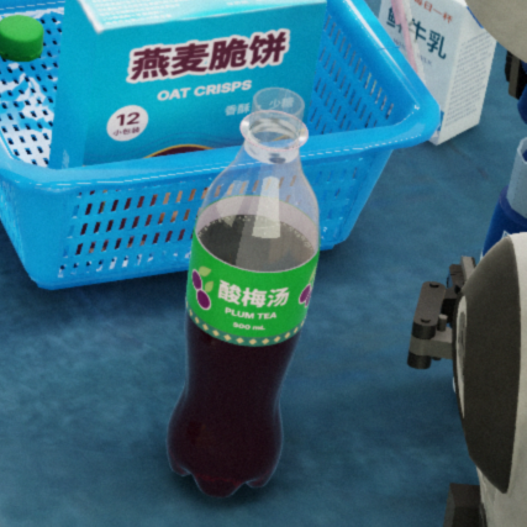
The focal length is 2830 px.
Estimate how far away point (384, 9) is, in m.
1.73
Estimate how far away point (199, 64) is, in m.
1.55
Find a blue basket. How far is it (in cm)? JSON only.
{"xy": [25, 214], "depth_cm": 155.1}
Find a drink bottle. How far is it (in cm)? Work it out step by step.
Pixel: (268, 286)
Endpoints: (187, 282), (308, 302)
Size in the image = sqrt((308 - 187)^2 + (302 - 282)^2) = 123 px
Actual size ≈ 6.1 cm
Depth = focal length * actual size / size in the image = 2830 * 6.1 / 123 = 140.3 cm
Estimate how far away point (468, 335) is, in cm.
120.9
